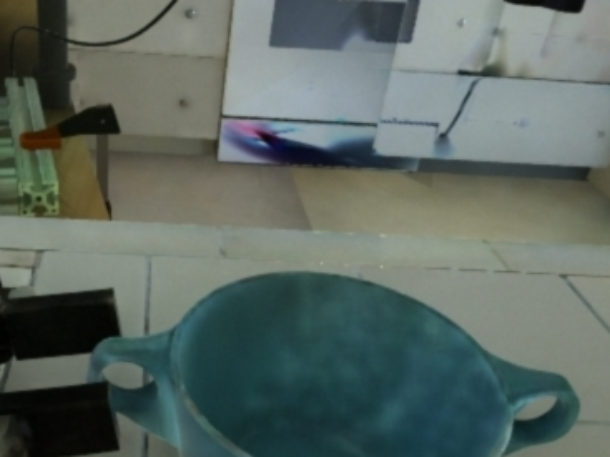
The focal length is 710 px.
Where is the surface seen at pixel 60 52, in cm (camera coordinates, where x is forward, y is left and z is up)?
(88.9, 31.3, 22.6)

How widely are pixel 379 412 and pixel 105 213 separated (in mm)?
503

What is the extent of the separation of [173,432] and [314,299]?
0.076 meters

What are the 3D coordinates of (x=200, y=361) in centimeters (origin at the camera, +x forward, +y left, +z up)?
(23.4, 3.5, -4.5)

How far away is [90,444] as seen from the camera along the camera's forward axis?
0.191m

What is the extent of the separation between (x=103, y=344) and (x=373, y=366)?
0.103 m

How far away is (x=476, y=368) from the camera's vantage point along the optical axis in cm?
23.0

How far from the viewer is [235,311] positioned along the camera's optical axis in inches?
9.57

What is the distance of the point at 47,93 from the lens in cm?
90.7

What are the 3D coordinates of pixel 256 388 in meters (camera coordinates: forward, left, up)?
(0.262, 0.018, -0.059)

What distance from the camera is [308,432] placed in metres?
0.267

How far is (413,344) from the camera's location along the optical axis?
0.823 ft

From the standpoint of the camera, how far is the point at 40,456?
0.624 feet

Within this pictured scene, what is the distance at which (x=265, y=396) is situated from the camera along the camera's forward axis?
0.868 ft

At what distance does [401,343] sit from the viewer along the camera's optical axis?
253 millimetres
